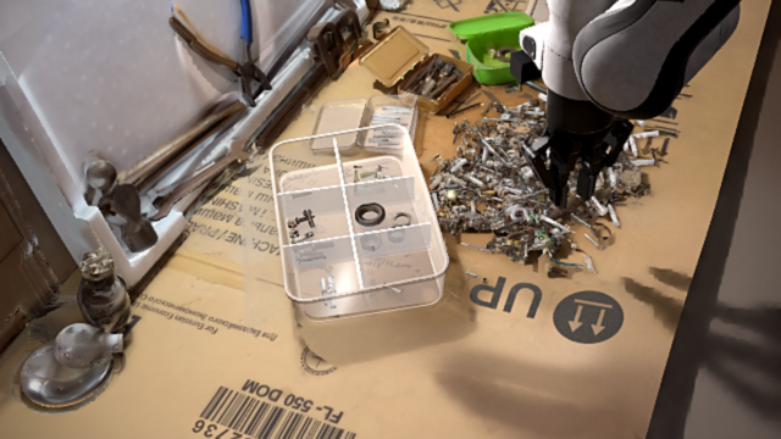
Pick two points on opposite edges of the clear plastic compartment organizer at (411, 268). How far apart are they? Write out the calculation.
Actual span ~ 19.5 cm
Opposite edges: (278, 235), (434, 210)
Span in pixels = sqrt((434 - 278)**2 + (235 - 210)**2) = 158 px
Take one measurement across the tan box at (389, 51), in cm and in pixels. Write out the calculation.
Actual span ~ 6.7 cm
Opposite edges: (379, 40), (407, 70)
Span in pixels = sqrt((407 - 379)**2 + (70 - 40)**2) = 41 px
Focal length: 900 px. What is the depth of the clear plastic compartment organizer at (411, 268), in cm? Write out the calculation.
Depth = focal length * actual span / span in pixels = 900 * 19.5 / 158 = 111.1 cm
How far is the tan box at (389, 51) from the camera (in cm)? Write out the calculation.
Depth = focal length * actual span / span in pixels = 900 * 6.7 / 41 = 147.1 cm
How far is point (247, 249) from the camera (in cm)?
114.1
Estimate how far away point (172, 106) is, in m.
1.19
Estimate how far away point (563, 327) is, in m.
1.02
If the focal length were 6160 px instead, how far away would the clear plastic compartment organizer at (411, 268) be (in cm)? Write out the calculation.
Depth = focal length * actual span / span in pixels = 6160 * 19.5 / 158 = 760.3 cm
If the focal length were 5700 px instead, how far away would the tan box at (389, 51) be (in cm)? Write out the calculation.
Depth = focal length * actual span / span in pixels = 5700 * 6.7 / 41 = 931.5 cm
